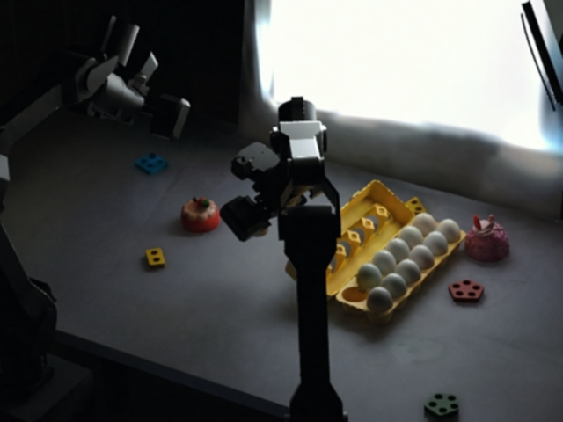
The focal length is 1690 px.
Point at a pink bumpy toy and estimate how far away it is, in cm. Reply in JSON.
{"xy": [481, 244], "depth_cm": 270.3}
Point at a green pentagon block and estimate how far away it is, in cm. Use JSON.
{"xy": [440, 404], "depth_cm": 240.6}
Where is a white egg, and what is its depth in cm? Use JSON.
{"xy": [377, 298], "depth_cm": 255.4}
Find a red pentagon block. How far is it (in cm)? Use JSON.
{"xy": [474, 290], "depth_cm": 263.3}
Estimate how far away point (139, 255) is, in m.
2.746
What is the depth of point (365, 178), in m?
2.927
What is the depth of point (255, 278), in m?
2.688
